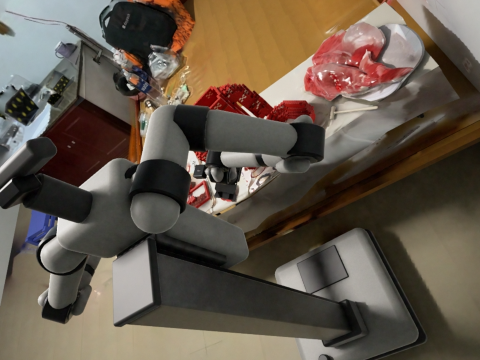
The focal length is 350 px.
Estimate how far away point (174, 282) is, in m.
0.637
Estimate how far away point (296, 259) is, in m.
1.600
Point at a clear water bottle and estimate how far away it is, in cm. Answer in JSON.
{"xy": [150, 93], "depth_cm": 223.6}
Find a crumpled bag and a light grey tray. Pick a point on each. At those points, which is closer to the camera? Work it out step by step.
Crumpled bag: at (161, 71), depth ≈ 238.2 cm
Light grey tray: at (399, 35), depth ≈ 105.1 cm
Compare the depths: 105.1 < 238.2
Answer: light grey tray
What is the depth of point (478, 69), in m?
1.048
